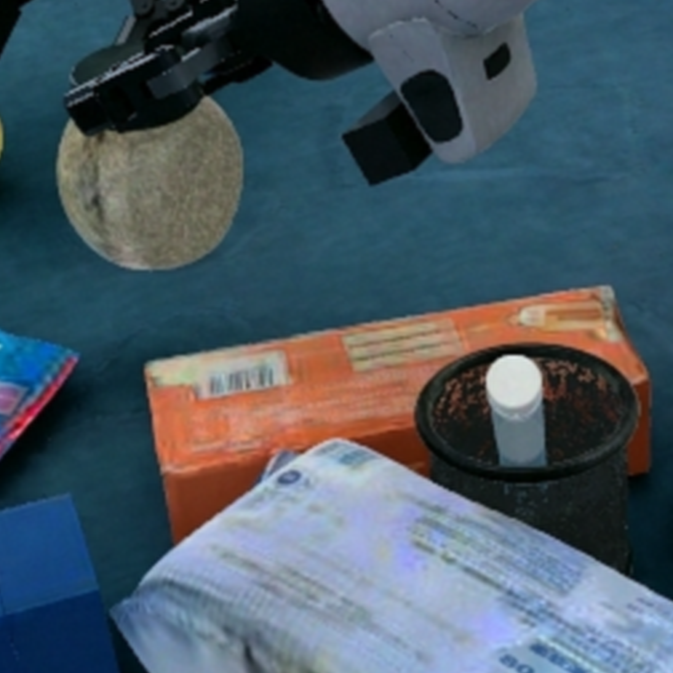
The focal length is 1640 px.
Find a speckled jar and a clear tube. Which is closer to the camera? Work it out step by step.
Speckled jar: at (145, 188), depth ≈ 76.4 cm
Clear tube: at (514, 439), depth ≈ 59.7 cm
Depths: 59.7 < 76.4
Closer: clear tube
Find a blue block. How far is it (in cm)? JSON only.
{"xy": [54, 626], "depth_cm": 62.9}
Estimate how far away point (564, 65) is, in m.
1.145
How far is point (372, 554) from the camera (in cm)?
60.8
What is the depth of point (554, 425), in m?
0.728
